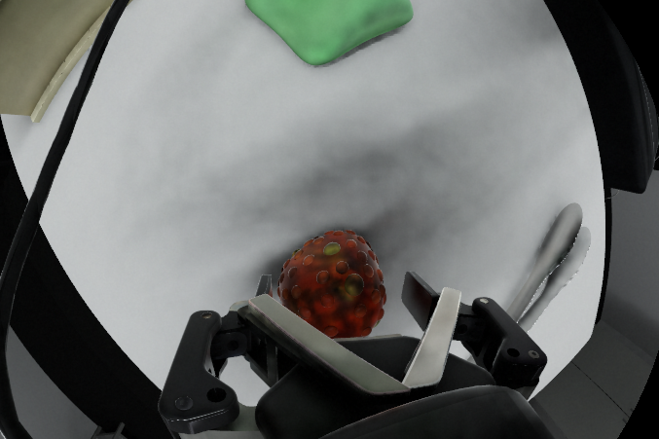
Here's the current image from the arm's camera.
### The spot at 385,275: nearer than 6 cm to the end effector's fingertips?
Yes.

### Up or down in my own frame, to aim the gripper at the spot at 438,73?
It's up.

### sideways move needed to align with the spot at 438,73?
Close to 7.7 cm to the right.

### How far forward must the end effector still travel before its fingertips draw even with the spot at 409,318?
Close to 1.7 cm.

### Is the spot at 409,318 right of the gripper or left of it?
Going by the photo, right.

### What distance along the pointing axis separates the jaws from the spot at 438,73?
Estimated 1.8 cm.

